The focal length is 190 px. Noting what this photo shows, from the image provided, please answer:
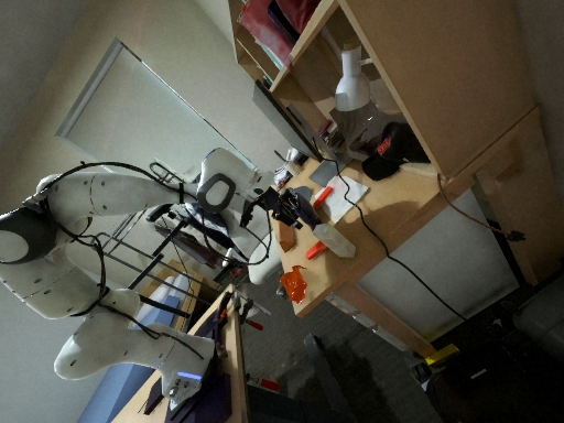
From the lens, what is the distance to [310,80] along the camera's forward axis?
3.910ft

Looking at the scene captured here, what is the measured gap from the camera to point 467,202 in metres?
0.579

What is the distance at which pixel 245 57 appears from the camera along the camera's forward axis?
1.259m

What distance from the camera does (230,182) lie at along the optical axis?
1.718 ft

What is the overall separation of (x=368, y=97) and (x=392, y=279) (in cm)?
61.5

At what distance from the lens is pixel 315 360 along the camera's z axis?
114.7 cm

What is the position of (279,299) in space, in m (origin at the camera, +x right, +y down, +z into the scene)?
(-0.027, 0.852, 1.865)

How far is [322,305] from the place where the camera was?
1.463m

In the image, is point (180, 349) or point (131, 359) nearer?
point (131, 359)

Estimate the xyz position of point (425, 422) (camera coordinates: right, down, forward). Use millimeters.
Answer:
(578, 848, 771)

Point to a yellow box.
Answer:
(445, 356)

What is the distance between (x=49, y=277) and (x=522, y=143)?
1201mm

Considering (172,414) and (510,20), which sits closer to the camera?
(510,20)

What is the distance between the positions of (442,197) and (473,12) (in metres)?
0.367

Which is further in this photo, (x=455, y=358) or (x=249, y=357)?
(x=249, y=357)

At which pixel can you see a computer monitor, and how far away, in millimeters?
[300,133], 681 millimeters

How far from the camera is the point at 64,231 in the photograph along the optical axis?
0.427 m

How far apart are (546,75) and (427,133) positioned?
0.816ft

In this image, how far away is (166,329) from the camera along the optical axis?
0.635 m
